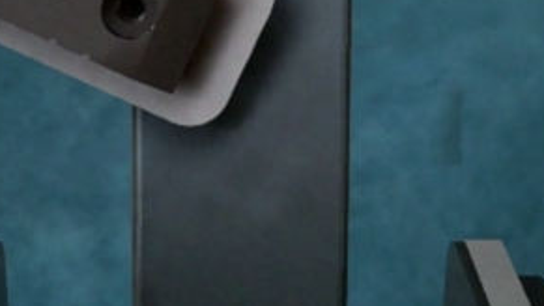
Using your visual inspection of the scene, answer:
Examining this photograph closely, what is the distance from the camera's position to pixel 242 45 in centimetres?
15.5

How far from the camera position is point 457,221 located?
333 mm

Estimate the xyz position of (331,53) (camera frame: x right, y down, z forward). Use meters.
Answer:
(0.007, -0.012, 0.162)

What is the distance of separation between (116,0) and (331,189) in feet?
0.122

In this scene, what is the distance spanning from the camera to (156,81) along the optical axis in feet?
0.490

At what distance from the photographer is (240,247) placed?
16.5cm

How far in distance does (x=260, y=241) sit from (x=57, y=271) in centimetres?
23.7

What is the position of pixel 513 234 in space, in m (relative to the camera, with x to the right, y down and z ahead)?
(0.059, 0.020, 0.326)

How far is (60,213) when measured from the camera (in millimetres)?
394

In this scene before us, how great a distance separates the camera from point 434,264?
0.335m

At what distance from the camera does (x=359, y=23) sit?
352 mm

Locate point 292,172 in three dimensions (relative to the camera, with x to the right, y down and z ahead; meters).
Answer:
(0.003, 0.002, 0.164)

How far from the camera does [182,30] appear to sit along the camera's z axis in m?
0.148

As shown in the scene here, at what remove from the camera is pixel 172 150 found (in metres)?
0.163
